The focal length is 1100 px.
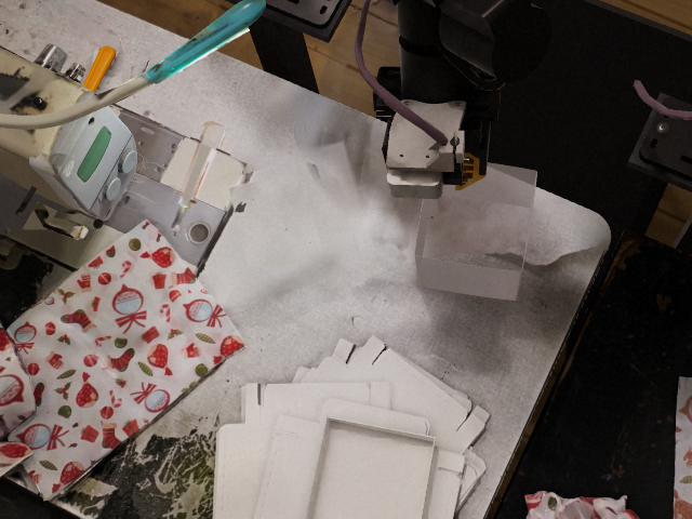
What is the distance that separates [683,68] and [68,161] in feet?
2.657

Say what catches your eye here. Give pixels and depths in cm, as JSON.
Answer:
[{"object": "flat white cardboard", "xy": [255, 441], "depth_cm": 102.7}, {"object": "translucent packaging", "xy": [484, 281], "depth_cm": 100.2}]

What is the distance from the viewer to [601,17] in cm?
138.9

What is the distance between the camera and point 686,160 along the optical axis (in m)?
1.057

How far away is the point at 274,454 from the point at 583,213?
1.234 feet

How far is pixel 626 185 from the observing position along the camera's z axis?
4.338ft

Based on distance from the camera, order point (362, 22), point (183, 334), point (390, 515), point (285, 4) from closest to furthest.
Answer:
point (362, 22) → point (390, 515) → point (183, 334) → point (285, 4)

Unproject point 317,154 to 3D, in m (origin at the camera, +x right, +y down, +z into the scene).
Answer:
(-0.029, -0.107, 1.113)

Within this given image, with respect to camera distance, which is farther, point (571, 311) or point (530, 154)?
point (530, 154)

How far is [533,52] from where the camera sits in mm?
784

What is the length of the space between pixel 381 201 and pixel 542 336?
0.677ft

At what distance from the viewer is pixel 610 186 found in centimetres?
132.4

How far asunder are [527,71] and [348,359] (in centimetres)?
36.6

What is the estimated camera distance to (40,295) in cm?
109.9

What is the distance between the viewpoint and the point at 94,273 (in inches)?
43.02

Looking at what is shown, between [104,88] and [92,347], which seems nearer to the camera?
[92,347]

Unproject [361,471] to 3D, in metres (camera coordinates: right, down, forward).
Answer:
(0.014, 0.194, 1.006)

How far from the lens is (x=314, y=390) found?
1035 millimetres
